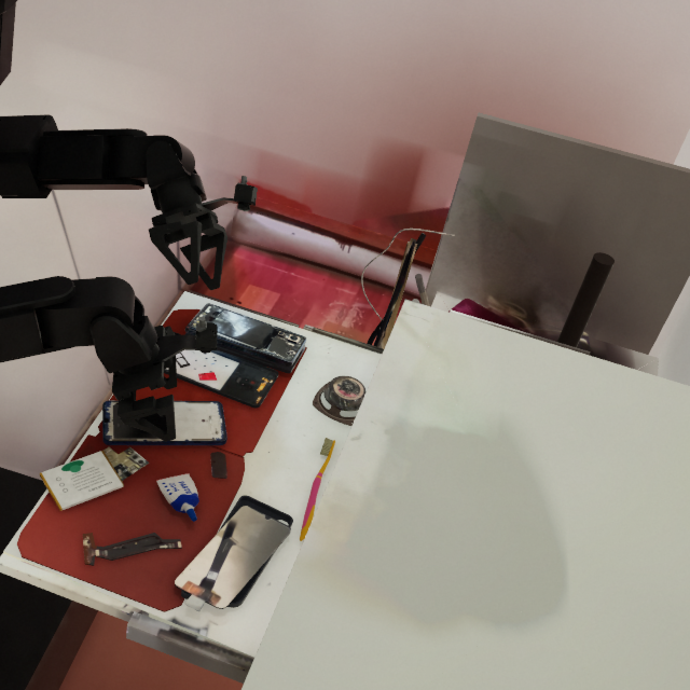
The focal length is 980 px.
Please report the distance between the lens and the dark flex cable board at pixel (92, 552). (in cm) Around 113.4 centimeters.
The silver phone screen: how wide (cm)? Around 6.6 centimeters.
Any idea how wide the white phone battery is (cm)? Around 8.5 centimeters.
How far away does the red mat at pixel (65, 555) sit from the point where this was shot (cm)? Around 113.0 centimeters.
